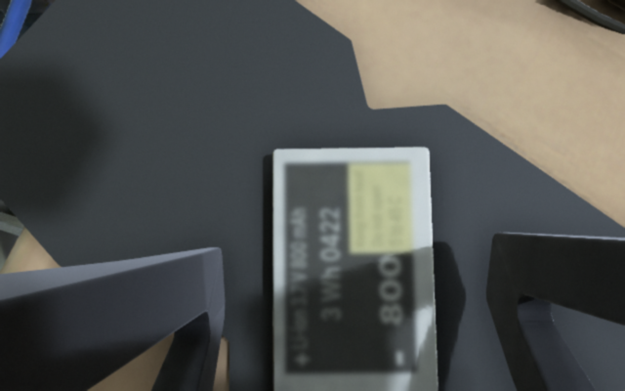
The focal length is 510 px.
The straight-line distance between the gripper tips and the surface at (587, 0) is 8.5 centimeters.
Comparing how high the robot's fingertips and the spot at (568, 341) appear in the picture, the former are higher.
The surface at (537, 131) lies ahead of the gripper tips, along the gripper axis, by 2.4 centimeters.
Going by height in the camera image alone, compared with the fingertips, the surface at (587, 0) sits higher.
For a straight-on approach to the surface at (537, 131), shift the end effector 4.3 centimeters right and 2.3 centimeters up.
